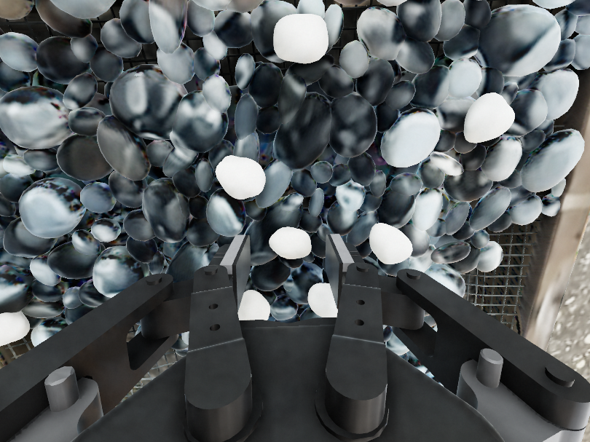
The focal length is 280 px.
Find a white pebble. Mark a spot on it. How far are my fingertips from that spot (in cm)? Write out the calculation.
Where the fingertips would meet: at (287, 255), depth ≈ 15.0 cm
White pebble: at (291, 240), depth ≈ 14.6 cm
Ahead = object depth − fingertip depth = 14.6 − 15.0 = -0.4 cm
Right of the fingertips ≈ 0.2 cm
Down from the fingertips ≈ -0.8 cm
Total distance = √(ahead² + right² + down²) = √((-0.4)² + 0.2² + (-0.8)²) = 0.9 cm
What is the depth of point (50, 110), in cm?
12.8
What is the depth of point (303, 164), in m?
0.15
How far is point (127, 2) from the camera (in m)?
0.12
